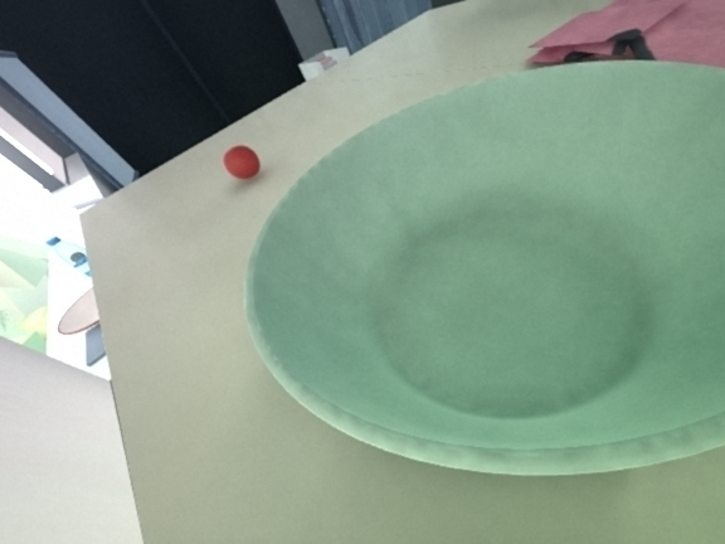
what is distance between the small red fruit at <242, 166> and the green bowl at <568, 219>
Somewhere around 29.0 cm.
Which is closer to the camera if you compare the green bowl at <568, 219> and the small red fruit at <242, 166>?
The nearer one is the green bowl.
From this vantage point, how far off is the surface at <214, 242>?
Approximately 25.9 cm.
